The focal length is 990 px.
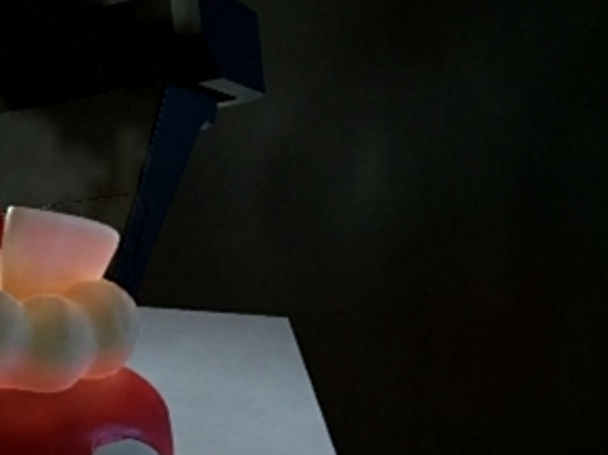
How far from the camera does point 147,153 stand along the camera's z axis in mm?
173

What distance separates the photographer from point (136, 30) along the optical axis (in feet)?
0.715

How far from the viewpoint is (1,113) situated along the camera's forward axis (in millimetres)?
184

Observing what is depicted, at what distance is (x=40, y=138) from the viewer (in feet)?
0.591

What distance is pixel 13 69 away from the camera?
184mm

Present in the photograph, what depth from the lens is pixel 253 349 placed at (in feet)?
2.012

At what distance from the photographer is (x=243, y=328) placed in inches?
27.92

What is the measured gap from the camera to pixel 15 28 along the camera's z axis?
175 millimetres
